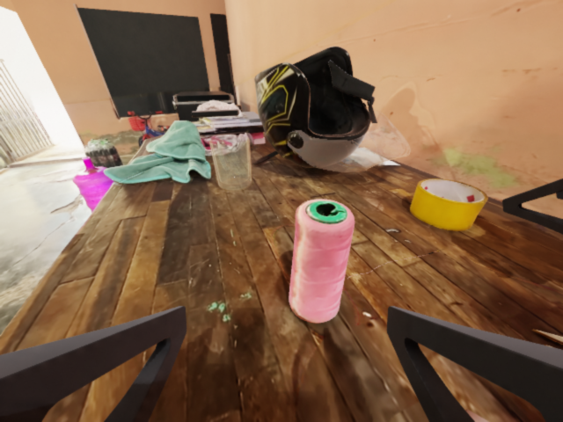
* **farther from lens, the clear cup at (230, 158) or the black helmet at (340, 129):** The black helmet
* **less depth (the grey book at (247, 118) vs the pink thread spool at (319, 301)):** The pink thread spool
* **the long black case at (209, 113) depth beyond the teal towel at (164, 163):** 19.2 cm
